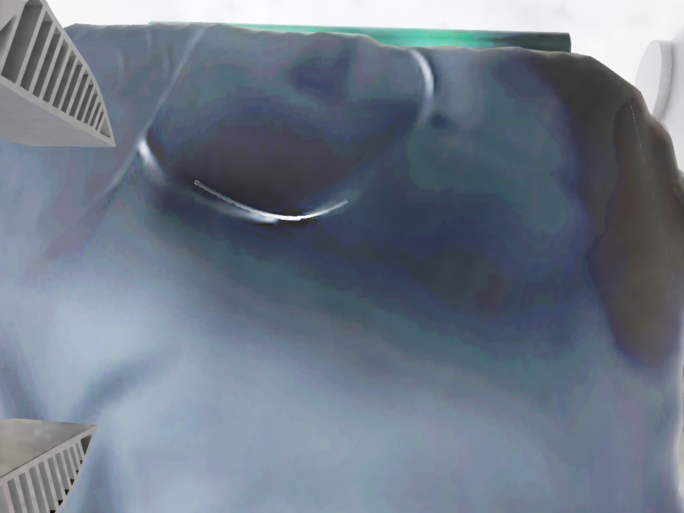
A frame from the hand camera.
Quick sanity check: the dark fabric at 664,195 more than 390 mm out from the camera? Yes or no? No
Which is more close to camera, the point at 20,29 or the point at 272,280? point at 20,29
How far does the camera sit from the point at 331,429? I need it in mm. 192
What distance separates the point at 214,462 from the camera? I need it in mm. 202
Depth of the point at 33,492 from the viewer? I need it in mm. 140
Distance from the point at 331,429 to the dark fabric at 664,195? I need it in mm. 156
